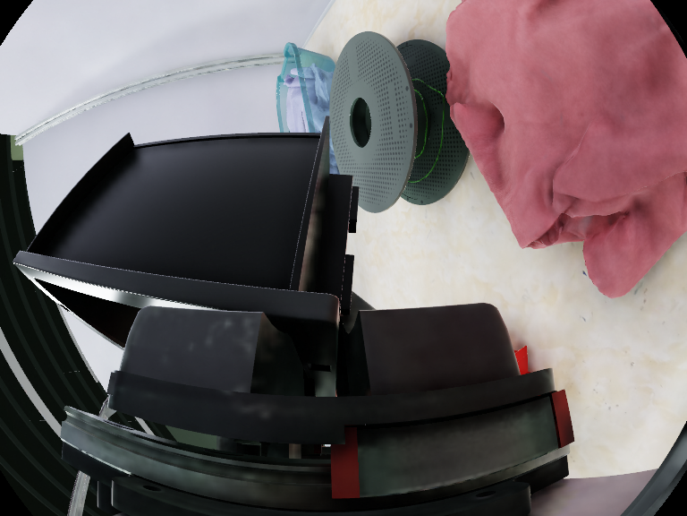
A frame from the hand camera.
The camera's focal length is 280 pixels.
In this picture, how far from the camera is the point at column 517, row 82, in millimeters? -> The depth is 122 mm.
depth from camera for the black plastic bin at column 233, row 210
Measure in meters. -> The depth is 0.072 m.
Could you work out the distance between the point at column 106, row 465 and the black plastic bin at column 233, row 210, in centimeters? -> ~6.6 cm
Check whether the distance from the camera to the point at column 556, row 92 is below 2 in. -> nope
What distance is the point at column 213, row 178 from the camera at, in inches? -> Maybe 3.2 in.
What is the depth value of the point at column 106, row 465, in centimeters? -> About 2.1 cm from the camera.
